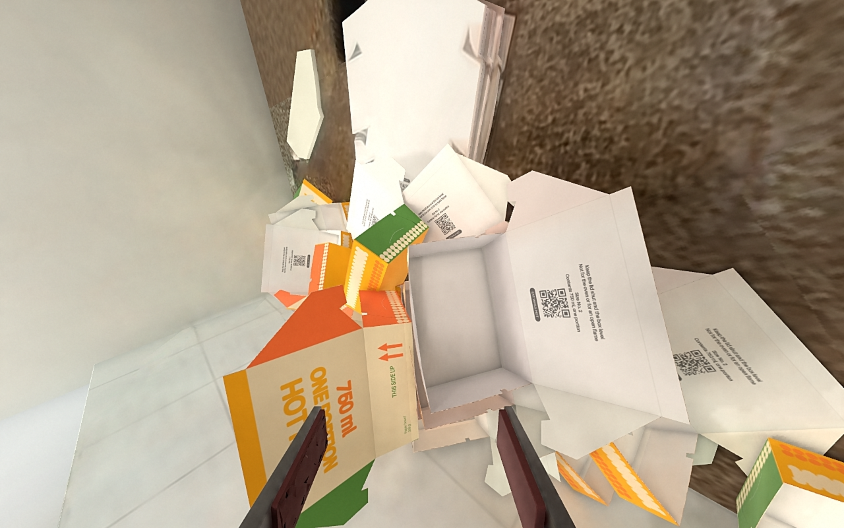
Horizontal and vertical move so the jaws point at the spot at x=521, y=233? -> I'd say 112 millimetres right and 79 millimetres up.
If the hand keeps moving straight where it points, how far until the fingertips are level with the open meal box at x=485, y=297? -> Close to 213 millimetres.
How far is the open meal box at x=485, y=297 displaced sideways from the gripper fingers? -> 88 millimetres right to line up with the open meal box at x=485, y=297.
Which way should I jog the tool to line it up with the spot at x=554, y=472, left or right? -> Right!
On which side, left or right, of the fingers is the spot at x=669, y=475? -> I'm going with right.
